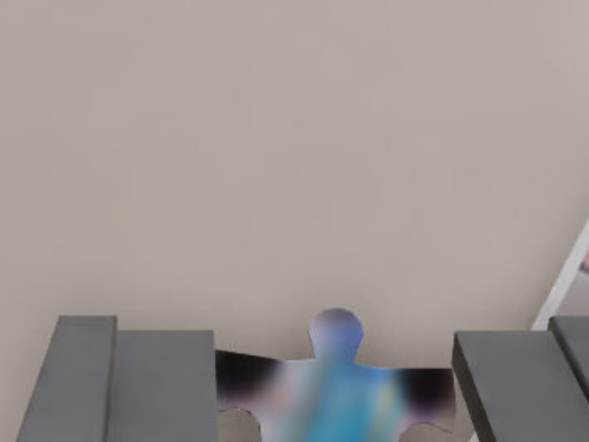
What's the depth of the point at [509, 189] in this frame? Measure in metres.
0.143 m.
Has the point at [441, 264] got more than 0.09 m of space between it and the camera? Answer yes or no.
Yes.
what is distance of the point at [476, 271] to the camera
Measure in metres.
Roughly 0.141 m from the viewpoint.
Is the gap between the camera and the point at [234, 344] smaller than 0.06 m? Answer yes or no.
No.
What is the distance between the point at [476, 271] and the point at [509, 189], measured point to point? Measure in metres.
Close to 0.010 m.
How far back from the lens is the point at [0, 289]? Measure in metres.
Looks like 0.136 m.
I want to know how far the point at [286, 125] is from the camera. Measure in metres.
0.143 m or so.
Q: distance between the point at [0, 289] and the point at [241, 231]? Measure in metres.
0.027 m
